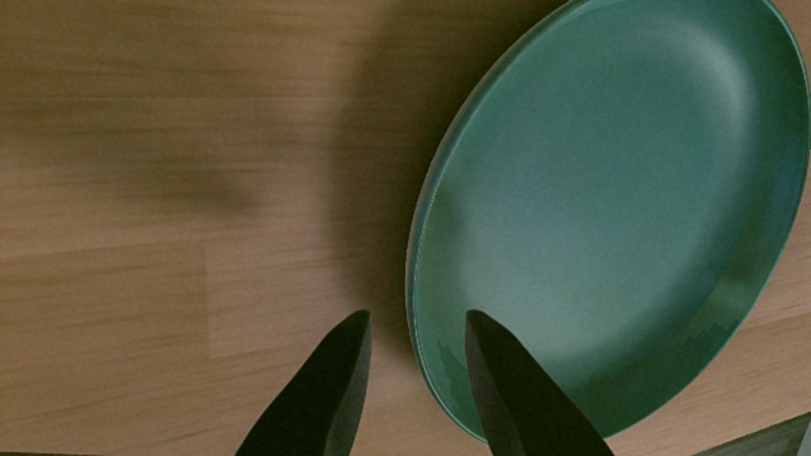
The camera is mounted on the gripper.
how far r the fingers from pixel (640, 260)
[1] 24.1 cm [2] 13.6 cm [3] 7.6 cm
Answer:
2
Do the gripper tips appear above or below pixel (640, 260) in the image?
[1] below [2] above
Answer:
1
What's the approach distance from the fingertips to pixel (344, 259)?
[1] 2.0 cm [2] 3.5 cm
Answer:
2
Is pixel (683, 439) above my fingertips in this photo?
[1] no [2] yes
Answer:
1
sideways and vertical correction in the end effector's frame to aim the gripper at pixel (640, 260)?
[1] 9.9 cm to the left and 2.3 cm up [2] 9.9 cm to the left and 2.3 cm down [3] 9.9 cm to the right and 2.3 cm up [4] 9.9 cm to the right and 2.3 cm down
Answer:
4
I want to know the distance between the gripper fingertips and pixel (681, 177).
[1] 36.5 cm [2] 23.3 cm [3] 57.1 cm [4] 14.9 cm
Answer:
4
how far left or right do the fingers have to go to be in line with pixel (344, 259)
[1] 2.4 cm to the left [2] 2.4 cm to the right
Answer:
1
